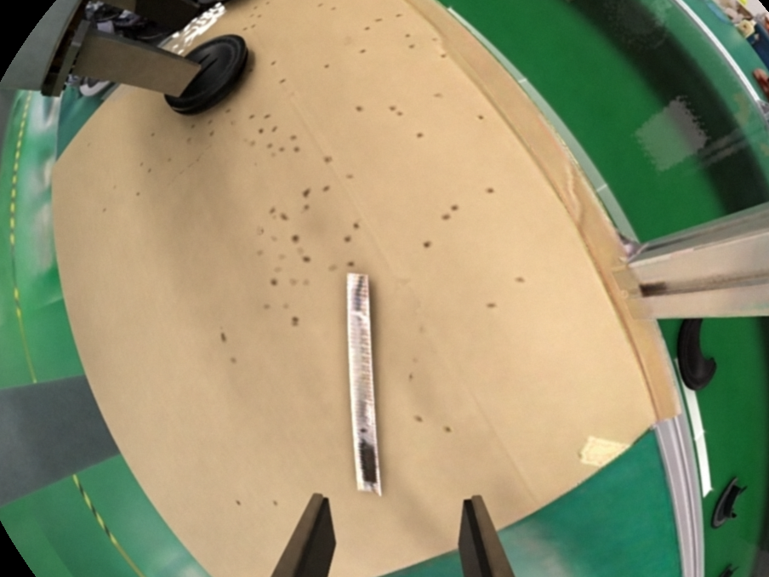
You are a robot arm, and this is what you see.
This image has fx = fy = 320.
To get my fingers lined up with the spot at pixel 691,401, which way and how far do I move sideways?
(a) 11.2 in left
(b) 11.2 in right
b
would 1.3 in of forward travel leave the gripper short of the thin white strip
(a) Yes
(b) No
a
Work out how the tool tip must move in its own frame to touch the spot at pixel 196,115.
(a) 6.7 in left; 9.2 in down; 4.2 in forward
(b) 6.7 in right; 9.2 in down; 4.2 in forward
(c) 6.7 in left; 9.2 in up; 4.2 in forward
(d) 6.7 in right; 9.2 in up; 4.2 in forward
c
Lining up with the thin white strip — what's the left/right and up/down move for the gripper?
(a) 0.9 in left; 1.8 in up
(b) 0.9 in left; 1.8 in down
(c) 0.9 in right; 1.8 in up
(d) 0.9 in right; 1.8 in down
a
The spot at pixel 475,2 is the target. How far do I shift sideways and vertically to align?
(a) 3.0 in right; 15.6 in up
(b) 3.0 in right; 15.6 in down
(c) 3.0 in left; 15.6 in down
(d) 3.0 in left; 15.6 in up
a
Distance of the spot at pixel 475,2 from the lens?
(a) 15.3 in
(b) 25.8 in
(c) 9.0 in
c
How far should I advance the hand so its fingertips are level with the spot at pixel 691,401?
(a) 4.2 in
(b) 2.0 in
(c) 1.0 in
(d) 0.5 in
a
